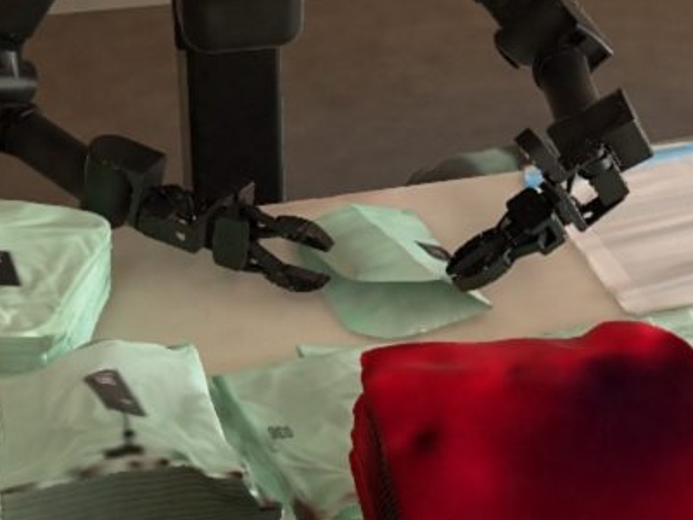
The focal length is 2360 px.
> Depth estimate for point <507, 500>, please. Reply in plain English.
I'd say 2.28m.
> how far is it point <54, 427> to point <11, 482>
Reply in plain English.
It comes to 0.14m.
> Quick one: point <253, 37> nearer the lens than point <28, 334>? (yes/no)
No
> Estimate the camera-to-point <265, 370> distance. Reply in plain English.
It's 2.93m away.
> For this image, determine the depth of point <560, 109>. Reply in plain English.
It's 3.32m away.
